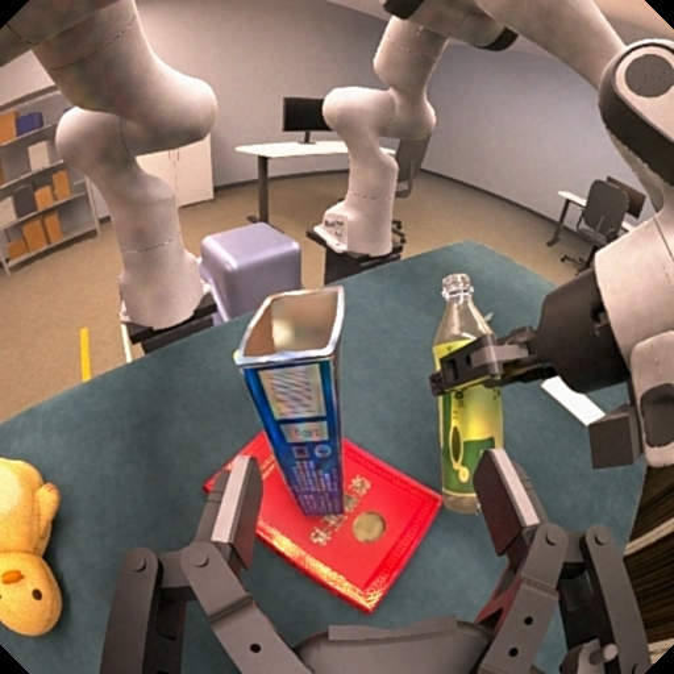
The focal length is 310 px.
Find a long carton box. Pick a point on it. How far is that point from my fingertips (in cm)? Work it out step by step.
Where the fingertips would meet: pixel (372, 461), depth ~ 11.5 cm
Long carton box: pixel (307, 450), depth ~ 18.8 cm
Ahead = object depth - fingertip depth = 18.8 - 11.5 = 7.3 cm
Right of the fingertips ~ -3.2 cm
Down from the fingertips ~ 2.4 cm
Total distance = sqrt(ahead**2 + right**2 + down**2) = sqrt(7.3**2 + (-3.2)**2 + 2.4**2) = 8.3 cm
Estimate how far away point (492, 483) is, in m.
0.095
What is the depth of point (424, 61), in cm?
38.2
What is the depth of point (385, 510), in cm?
29.2
